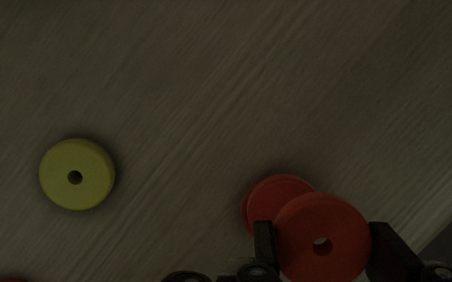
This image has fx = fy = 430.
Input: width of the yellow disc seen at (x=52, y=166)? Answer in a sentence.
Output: I'd put it at 3.6 cm.
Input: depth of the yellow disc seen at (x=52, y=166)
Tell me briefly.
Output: Looks like 21.4 cm.
